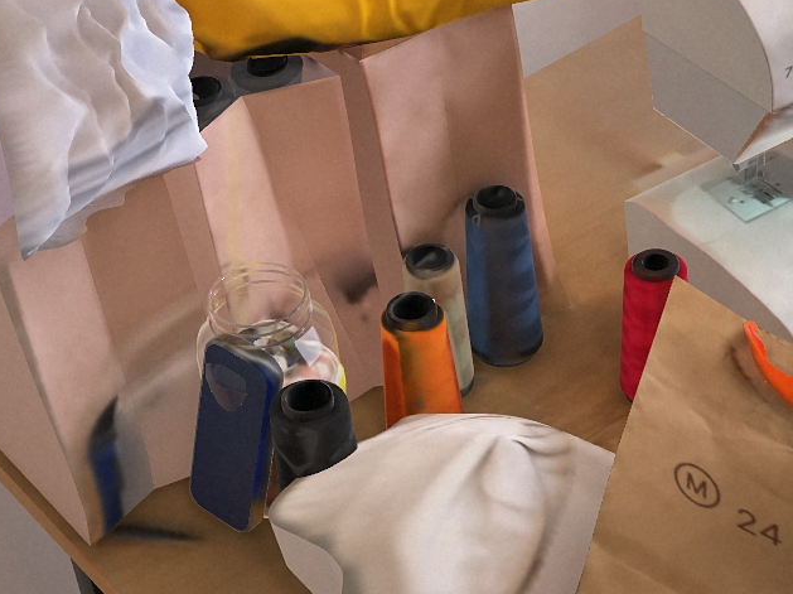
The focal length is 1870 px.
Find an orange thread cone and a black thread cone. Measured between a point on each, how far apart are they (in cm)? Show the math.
Orange thread cone: at (422, 349), depth ≈ 122.0 cm
Black thread cone: at (298, 419), depth ≈ 113.9 cm
Gap in the image plane ≈ 8.9 cm
Depth gap = 122.0 − 113.9 = 8.1 cm
Straight-line distance = √(gap in the image plane² + depth gap²) = √(8.9² + 8.1²) = 12.0 cm
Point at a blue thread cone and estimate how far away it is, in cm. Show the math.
Pixel: (491, 326)
Opposite edges: (466, 280), (534, 271)
Apparent size = √((534 − 466)² + (280 − 271)²) = 69 px
Real size ≈ 4.8 cm
Depth = focal length × real size ÷ apparent size = 1870 × 4.8 ÷ 69 = 130.1 cm
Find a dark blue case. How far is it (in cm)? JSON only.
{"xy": [246, 433], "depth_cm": 119.4}
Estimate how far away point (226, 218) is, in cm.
119.3
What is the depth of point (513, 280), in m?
1.295
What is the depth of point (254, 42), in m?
1.202
